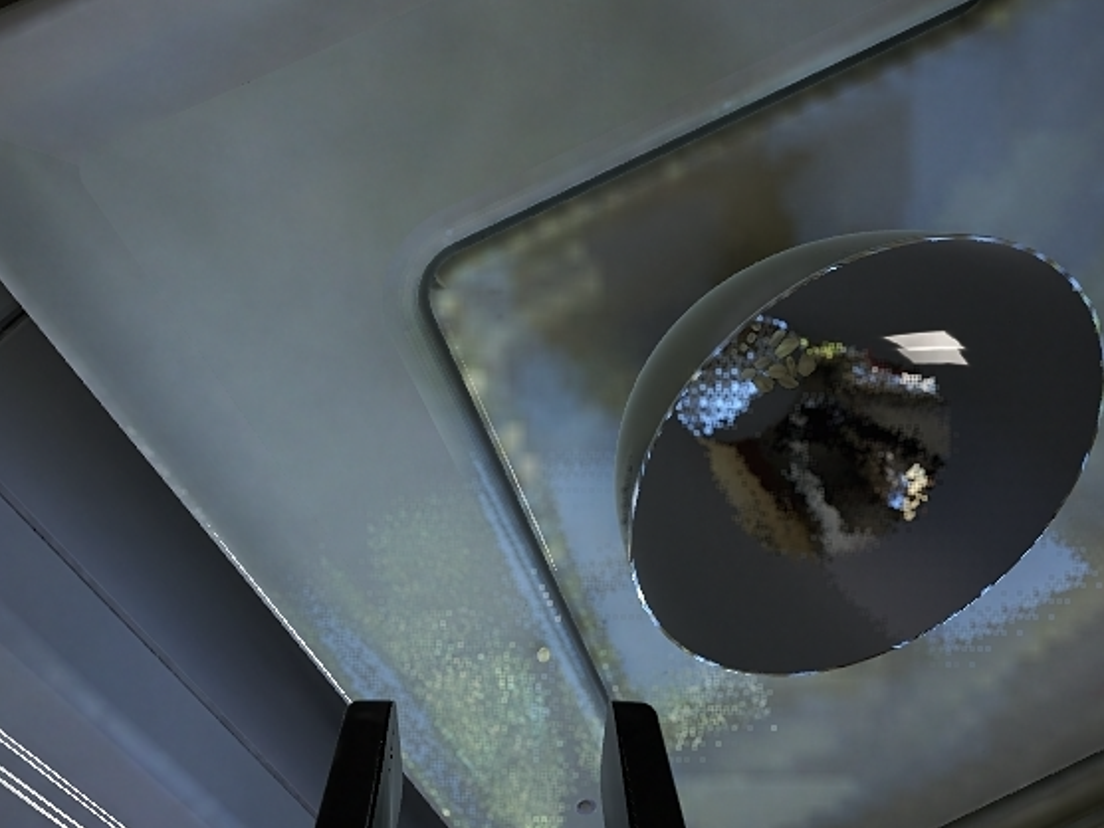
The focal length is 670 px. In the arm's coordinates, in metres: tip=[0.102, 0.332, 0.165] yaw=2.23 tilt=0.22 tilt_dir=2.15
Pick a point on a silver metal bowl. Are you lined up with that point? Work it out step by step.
Silver metal bowl: at (803, 517)
Where the gripper would land: (420, 418)
Gap right in the image ≈ 0.119 m
Gap up in the image ≈ -0.038 m
Image right, in the arm's axes = (cos(yaw), sin(yaw)) = (cos(2.23), sin(2.23)) = (-0.612, 0.790)
Image up, in the arm's axes = (-sin(yaw), cos(yaw)) = (-0.790, -0.612)
Move = gap right * image right + gap up * image up = 0.119 * (-0.612, 0.790) + (-0.038) * (-0.790, -0.612) = (-0.043, 0.117) m
Target = tip + move = (0.102, 0.332) + (-0.043, 0.117) = (0.059, 0.449) m
Length of the move = sqrt((-0.043)^2 + 0.117^2) = 0.125 m
Lined up (within 0.02 m)? 0.125 >= 0.02, so no
